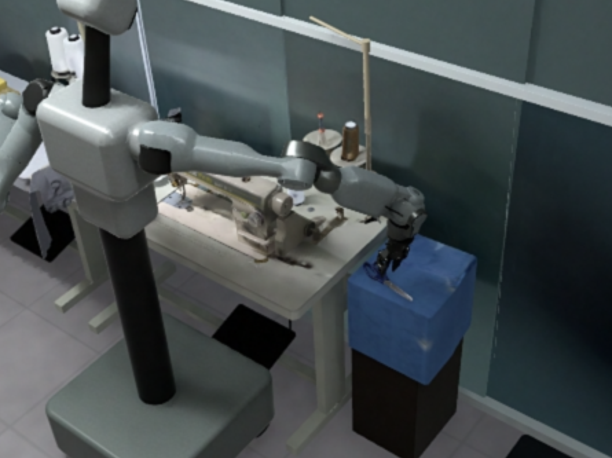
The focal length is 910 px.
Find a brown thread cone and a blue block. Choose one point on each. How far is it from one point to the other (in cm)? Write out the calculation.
Brown thread cone: pixel (347, 149), depth ≈ 275.5 cm
Blue block: pixel (387, 339), depth ≈ 273.8 cm
Offset in the image plane ≈ 58.8 cm
Depth offset = 275.5 - 273.8 = 1.7 cm
Total distance = √(offset in the image plane² + depth offset²) = √(58.8² + 1.7²) = 58.8 cm
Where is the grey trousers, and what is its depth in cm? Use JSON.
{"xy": [61, 193], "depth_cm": 307.4}
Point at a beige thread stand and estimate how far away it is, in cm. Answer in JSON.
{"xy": [323, 138], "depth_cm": 287.4}
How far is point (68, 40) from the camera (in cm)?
331.8
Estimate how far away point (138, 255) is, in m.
2.592
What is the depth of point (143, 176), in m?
2.348
